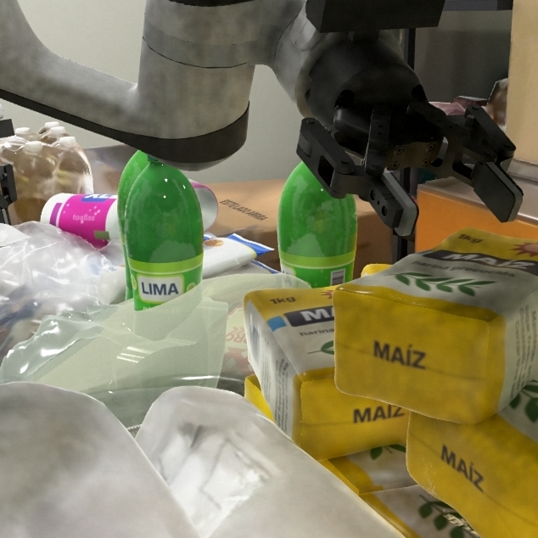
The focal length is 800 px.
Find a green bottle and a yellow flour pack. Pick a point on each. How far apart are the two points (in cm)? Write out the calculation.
Green bottle: pixel (154, 263), depth ≈ 100.1 cm
Yellow flour pack: pixel (449, 355), depth ≈ 40.6 cm
Offset across the image ≈ 19.0 cm
Depth offset = 100.1 - 40.6 = 59.5 cm
Distance = sqrt(offset across the image^2 + depth offset^2) = sqrt(19.0^2 + 59.5^2) = 62.5 cm
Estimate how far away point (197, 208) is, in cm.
101.3
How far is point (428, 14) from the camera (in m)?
0.554
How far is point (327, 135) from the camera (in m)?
0.519
